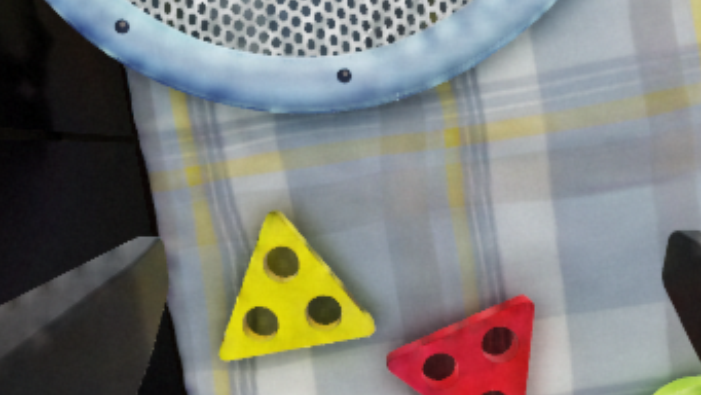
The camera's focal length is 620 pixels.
1. distance from the red triangle located at 467,338 to the surface at 356,223 (inches)? No need to be exact. Leave out the unit.
2
2. How far is the red triangle located at 467,338 from where the picture was taken (inches)? No need to be exact. Leave out the unit.
8
3. Depth to the yellow triangle located at 290,301, please. (in inches) No need to be exact. Leave out the unit.
8
